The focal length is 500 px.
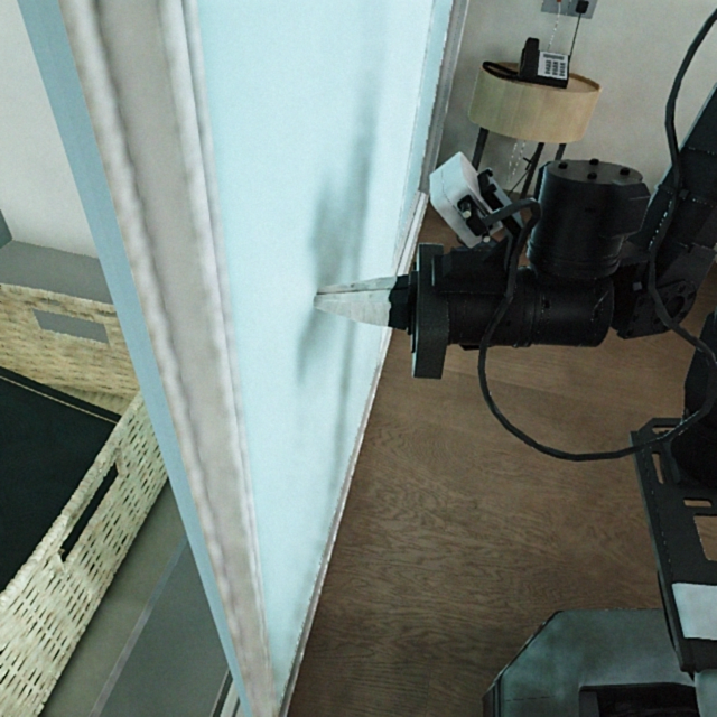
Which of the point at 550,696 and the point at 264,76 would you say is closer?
the point at 264,76

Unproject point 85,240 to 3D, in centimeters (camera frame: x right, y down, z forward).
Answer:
(-40.9, -17.7, 75.3)

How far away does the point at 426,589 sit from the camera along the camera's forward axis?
3.177 ft

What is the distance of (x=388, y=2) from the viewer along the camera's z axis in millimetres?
410

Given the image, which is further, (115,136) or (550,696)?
(550,696)

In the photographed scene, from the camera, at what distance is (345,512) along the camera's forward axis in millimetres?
1070

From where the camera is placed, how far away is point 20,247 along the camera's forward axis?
2.535 feet

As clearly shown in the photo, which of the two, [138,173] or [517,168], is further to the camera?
[517,168]

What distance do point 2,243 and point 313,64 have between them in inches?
28.85

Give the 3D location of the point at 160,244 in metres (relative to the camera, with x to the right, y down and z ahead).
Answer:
(-0.069, -0.040, 0.175)

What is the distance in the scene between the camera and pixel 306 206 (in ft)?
0.970

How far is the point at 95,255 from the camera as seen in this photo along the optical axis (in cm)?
77.0

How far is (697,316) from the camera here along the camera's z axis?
5.663 ft

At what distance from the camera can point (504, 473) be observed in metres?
1.181

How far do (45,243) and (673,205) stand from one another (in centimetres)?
82.5

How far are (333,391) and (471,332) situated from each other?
10.46 inches

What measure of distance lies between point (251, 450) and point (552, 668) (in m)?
0.587
